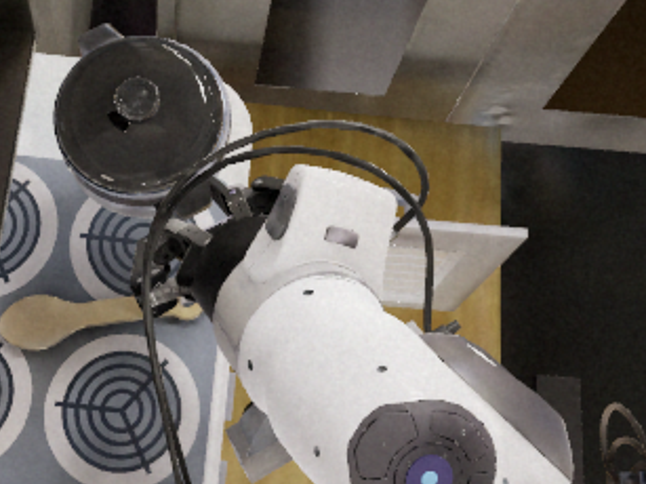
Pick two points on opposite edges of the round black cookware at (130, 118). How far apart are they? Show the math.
Actual span: about 12.0 cm
Edges: (71, 167), (203, 59)
Apparent span = sqrt((203 - 71)^2 + (167 - 59)^2) = 171 px
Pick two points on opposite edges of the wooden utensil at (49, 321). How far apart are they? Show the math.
Actual span: about 10.3 cm
Edges: (0, 321), (134, 321)
Apparent span = 134 - 0 = 134 px
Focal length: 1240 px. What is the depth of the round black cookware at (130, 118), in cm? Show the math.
Distance from the camera = focal length * actual span / apparent span = 1240 * 12.0 / 171 = 87.0 cm
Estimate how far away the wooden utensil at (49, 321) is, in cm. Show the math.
Distance from the camera = focal length * actual span / apparent span = 1240 * 10.3 / 134 = 95.3 cm
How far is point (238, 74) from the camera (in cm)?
178.9
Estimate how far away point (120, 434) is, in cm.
93.7
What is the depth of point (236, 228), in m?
0.736
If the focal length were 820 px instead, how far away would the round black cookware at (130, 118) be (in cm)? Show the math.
Distance from the camera = focal length * actual span / apparent span = 820 * 12.0 / 171 = 57.5 cm
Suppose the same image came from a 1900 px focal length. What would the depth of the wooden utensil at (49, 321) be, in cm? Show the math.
Distance from the camera = focal length * actual span / apparent span = 1900 * 10.3 / 134 = 146.0 cm
